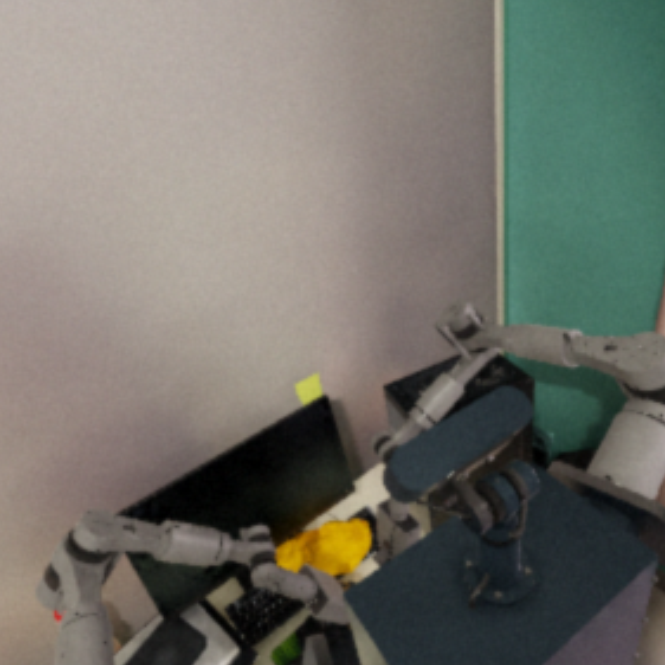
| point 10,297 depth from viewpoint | 0.97 metres |
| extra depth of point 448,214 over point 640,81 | 0.34 metres |
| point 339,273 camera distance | 1.36 metres |
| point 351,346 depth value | 1.48 metres |
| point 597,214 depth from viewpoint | 1.41 metres |
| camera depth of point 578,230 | 1.48 metres |
